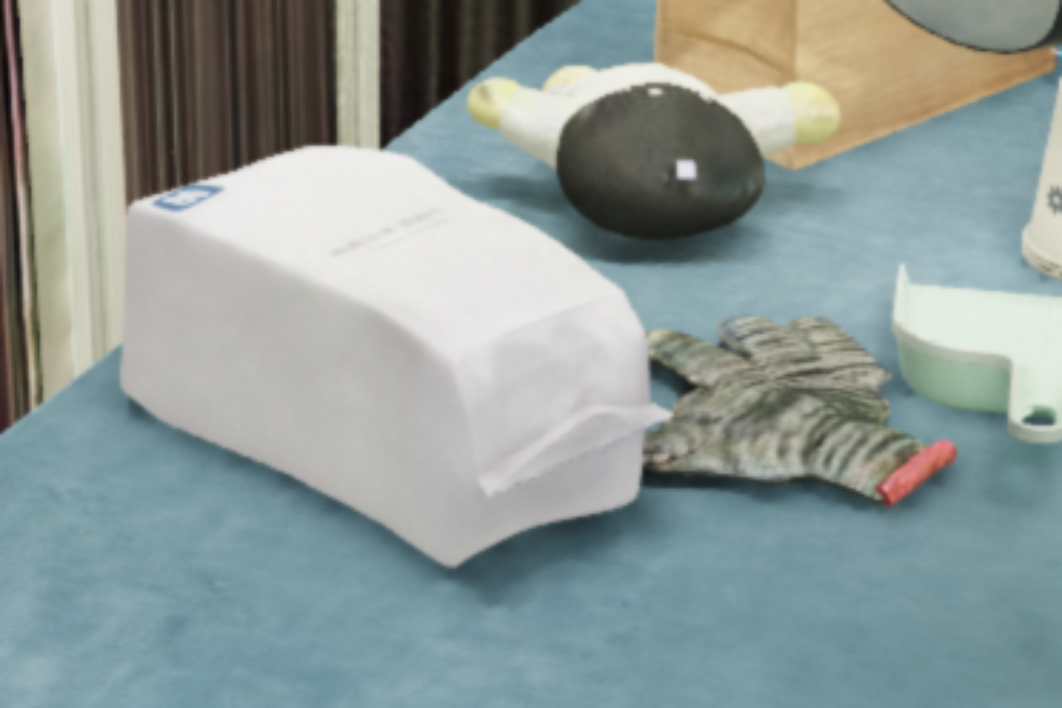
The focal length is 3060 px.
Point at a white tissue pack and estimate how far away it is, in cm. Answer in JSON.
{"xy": [392, 329], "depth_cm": 116.4}
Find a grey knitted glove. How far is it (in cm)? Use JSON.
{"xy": [780, 429], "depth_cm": 126.2}
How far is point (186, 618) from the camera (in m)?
1.15
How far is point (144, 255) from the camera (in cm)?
125.8
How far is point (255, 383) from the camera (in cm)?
123.9
